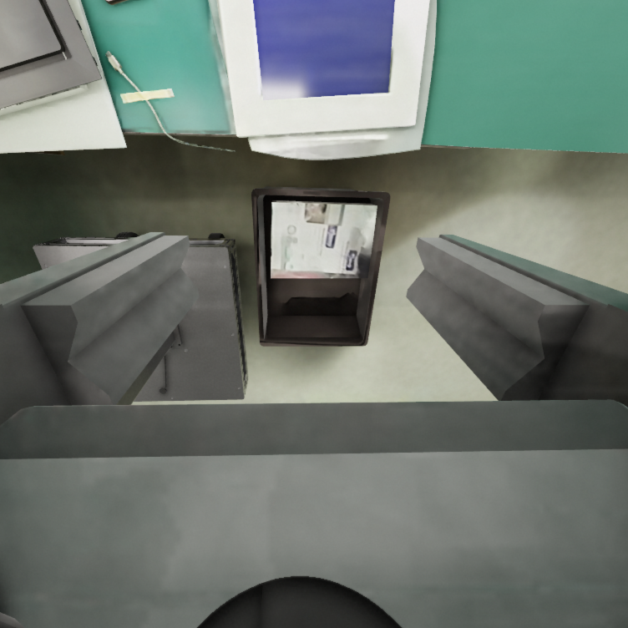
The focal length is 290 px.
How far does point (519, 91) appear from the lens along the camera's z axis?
538 mm

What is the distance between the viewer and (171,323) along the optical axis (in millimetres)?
78

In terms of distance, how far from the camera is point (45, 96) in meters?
0.46

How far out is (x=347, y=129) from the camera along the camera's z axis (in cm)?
51.8

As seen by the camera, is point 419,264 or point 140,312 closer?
point 140,312

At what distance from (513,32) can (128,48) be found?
0.61 m

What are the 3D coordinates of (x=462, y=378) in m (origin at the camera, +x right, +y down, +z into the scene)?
(0.877, 0.404, 1.717)

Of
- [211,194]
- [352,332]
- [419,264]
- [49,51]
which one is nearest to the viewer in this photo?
[49,51]

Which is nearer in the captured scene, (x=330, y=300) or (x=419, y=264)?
(x=330, y=300)

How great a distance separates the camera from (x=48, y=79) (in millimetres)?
444

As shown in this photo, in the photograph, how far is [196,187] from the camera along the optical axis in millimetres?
1178

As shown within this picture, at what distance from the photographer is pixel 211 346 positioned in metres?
1.01

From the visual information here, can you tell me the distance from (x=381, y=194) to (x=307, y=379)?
1082 mm

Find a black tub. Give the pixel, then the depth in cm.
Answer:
[334, 311], 114.8 cm

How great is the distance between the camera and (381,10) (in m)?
0.45

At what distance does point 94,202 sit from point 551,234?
2.00 m

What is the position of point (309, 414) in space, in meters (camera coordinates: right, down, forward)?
(0.000, 0.008, 0.022)

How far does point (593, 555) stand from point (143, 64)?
2.215 ft
